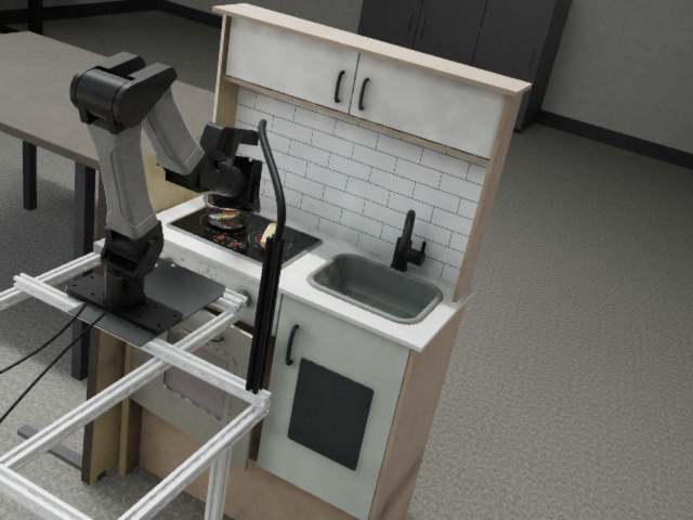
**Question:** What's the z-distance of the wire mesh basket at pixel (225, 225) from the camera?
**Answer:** 1.66 metres

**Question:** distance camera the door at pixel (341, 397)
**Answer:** 1.51 metres

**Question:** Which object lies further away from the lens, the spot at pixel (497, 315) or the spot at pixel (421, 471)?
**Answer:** the spot at pixel (497, 315)

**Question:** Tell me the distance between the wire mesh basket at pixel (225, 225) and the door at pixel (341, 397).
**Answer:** 0.44 metres

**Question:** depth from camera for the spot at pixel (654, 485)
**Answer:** 2.23 metres

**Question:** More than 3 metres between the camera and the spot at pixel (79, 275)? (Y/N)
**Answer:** N

